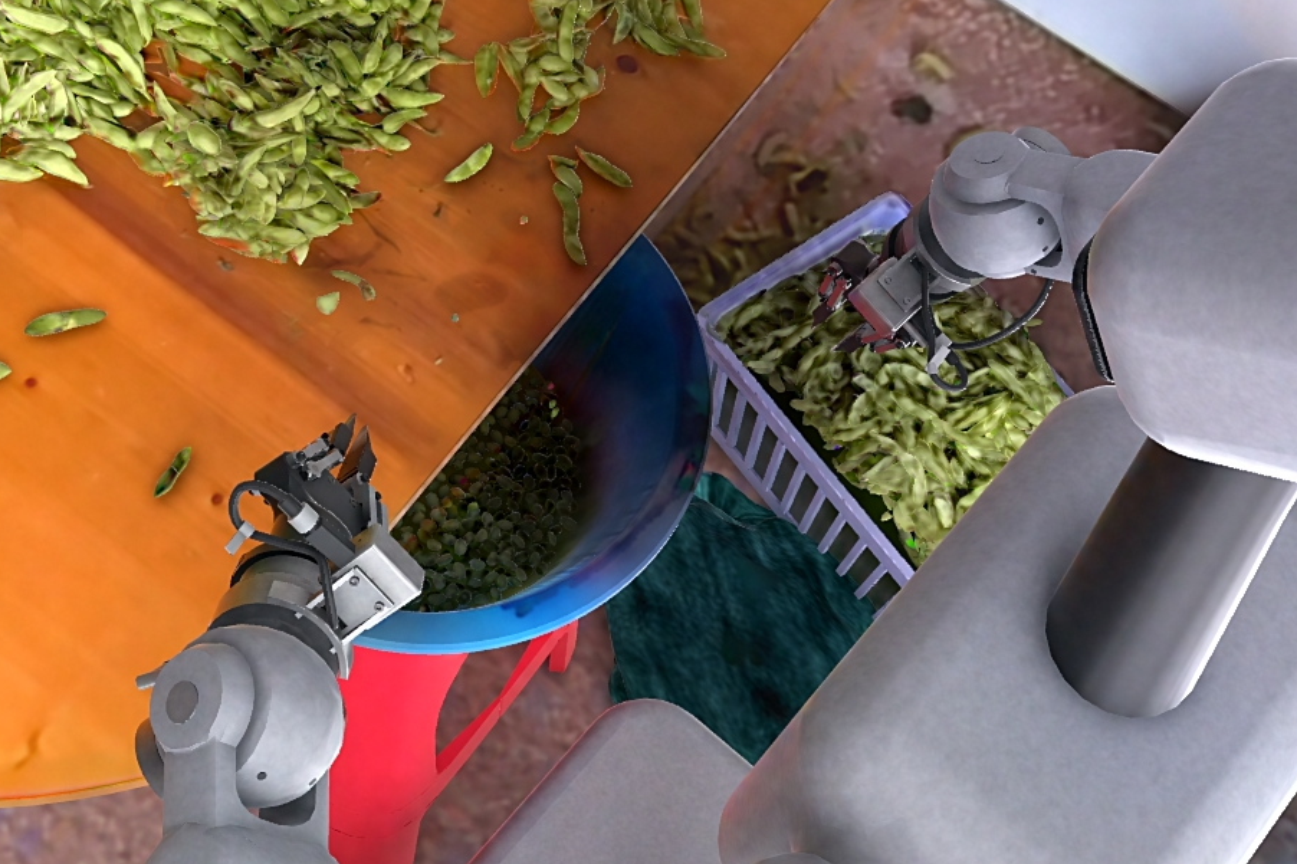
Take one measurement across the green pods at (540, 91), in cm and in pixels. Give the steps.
Real size ≈ 8.2 cm
Endpoints: (492, 41), (573, 124)
Apparent size = √((573 − 492)² + (124 − 41)²) = 116 px
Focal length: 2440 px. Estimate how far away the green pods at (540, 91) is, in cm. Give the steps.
Depth = focal length × real size ÷ apparent size = 2440 × 8.2 ÷ 116 = 172.5 cm
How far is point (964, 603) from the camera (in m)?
1.11
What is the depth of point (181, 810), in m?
1.22
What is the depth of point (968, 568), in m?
1.13
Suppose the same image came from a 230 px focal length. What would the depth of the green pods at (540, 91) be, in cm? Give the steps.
Depth = focal length × real size ÷ apparent size = 230 × 8.2 ÷ 116 = 16.3 cm
